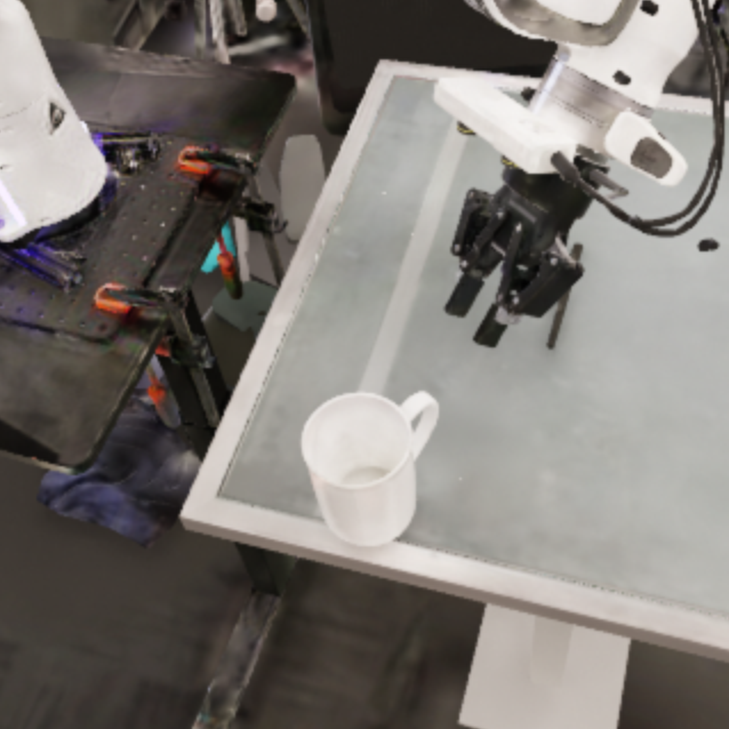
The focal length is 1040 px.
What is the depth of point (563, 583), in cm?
87.8
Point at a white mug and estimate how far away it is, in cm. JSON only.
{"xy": [362, 497], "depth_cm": 82.5}
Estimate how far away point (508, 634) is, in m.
1.95
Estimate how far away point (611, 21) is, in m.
0.73
